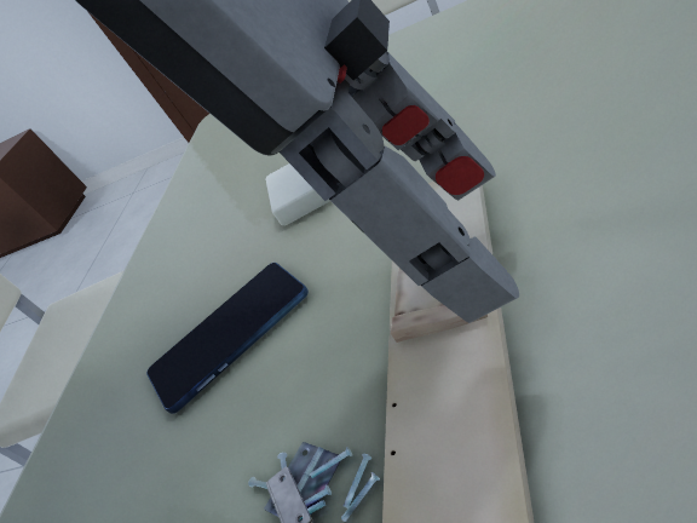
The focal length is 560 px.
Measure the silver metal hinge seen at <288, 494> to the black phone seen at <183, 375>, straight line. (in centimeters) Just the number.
18.3
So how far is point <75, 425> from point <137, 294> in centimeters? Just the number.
17.0
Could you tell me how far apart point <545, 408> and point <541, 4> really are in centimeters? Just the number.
59.4
